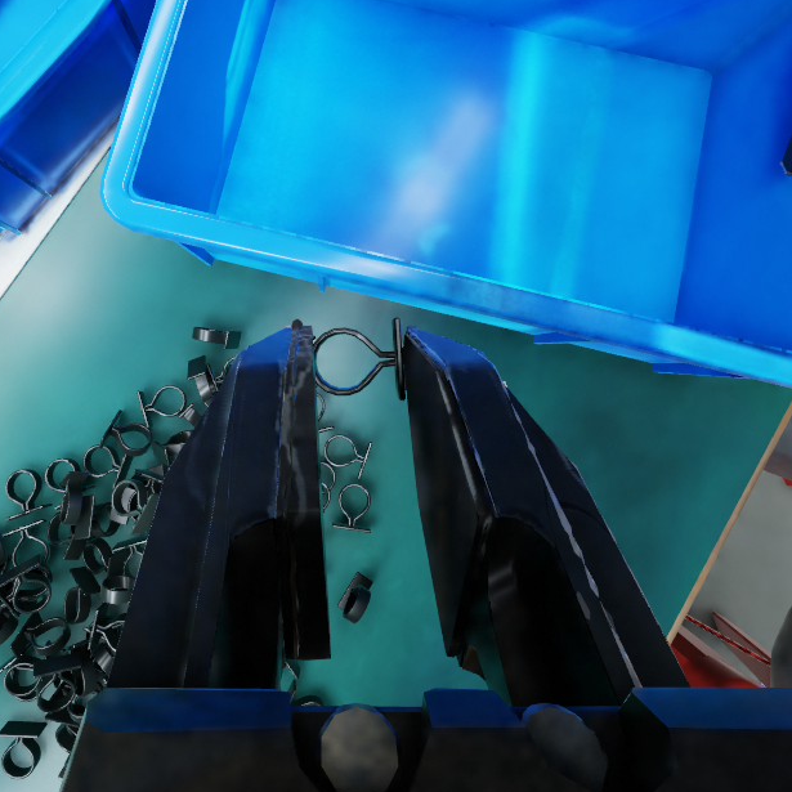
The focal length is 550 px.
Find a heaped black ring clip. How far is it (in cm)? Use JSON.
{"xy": [19, 645], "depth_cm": 19.9}
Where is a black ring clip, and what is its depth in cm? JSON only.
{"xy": [384, 363], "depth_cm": 9.9}
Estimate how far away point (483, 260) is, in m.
0.19
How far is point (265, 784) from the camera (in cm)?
2.2
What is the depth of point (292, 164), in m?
0.20
